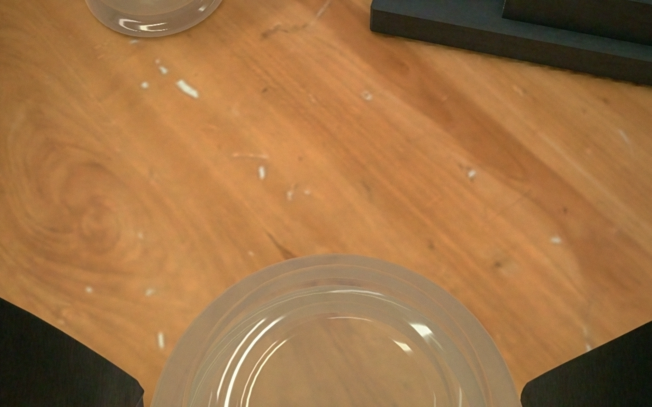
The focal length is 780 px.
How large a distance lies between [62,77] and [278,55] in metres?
0.067

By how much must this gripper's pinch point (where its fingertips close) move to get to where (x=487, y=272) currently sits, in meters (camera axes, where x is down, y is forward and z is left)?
(0.002, 0.123, -0.042)

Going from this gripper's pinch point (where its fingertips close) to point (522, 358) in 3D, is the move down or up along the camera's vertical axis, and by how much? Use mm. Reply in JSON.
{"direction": "down", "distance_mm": 22}

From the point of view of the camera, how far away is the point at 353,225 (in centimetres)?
21.3

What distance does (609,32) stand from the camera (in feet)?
0.736

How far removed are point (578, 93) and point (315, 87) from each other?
0.079m

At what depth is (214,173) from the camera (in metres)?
0.222

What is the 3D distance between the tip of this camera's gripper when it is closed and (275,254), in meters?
0.128

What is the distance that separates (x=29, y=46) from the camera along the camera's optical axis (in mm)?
247

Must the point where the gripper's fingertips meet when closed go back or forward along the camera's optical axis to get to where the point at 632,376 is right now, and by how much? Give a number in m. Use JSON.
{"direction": "back", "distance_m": 0.025}

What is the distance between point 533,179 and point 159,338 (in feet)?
0.364

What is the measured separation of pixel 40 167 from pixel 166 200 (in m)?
0.040

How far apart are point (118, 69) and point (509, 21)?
0.120m

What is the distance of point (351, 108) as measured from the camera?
232mm

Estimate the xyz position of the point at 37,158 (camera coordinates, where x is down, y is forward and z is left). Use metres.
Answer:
(-0.013, 0.226, 0.084)

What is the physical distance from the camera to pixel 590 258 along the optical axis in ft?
0.676

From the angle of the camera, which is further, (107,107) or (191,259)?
(107,107)

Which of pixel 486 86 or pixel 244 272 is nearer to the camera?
pixel 244 272

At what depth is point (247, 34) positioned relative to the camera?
0.810 ft

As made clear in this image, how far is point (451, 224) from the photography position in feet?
0.695

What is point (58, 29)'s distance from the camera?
25.0 centimetres

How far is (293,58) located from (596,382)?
0.190 m

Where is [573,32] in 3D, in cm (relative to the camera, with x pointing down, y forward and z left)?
(-5.0, 22.8, -7.3)

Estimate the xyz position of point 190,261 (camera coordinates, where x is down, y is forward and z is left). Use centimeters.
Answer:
(1.6, 20.8, 3.6)
